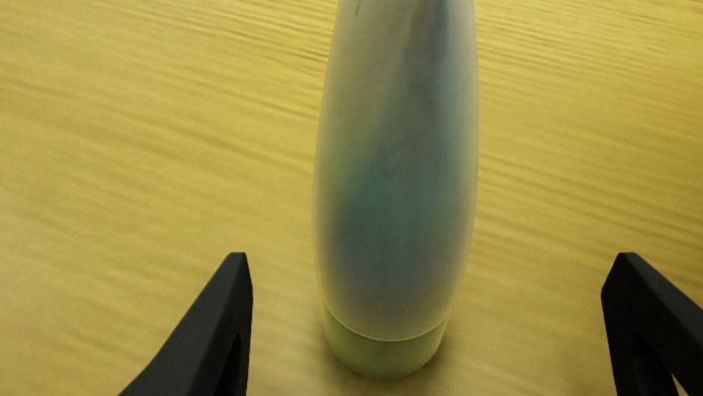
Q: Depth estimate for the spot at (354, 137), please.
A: roughly 8.5cm
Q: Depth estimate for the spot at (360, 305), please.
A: roughly 12.2cm
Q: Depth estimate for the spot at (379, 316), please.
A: roughly 12.3cm
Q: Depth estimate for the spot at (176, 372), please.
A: roughly 8.6cm
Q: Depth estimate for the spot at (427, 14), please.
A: roughly 6.0cm
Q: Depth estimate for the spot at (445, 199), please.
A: roughly 9.1cm
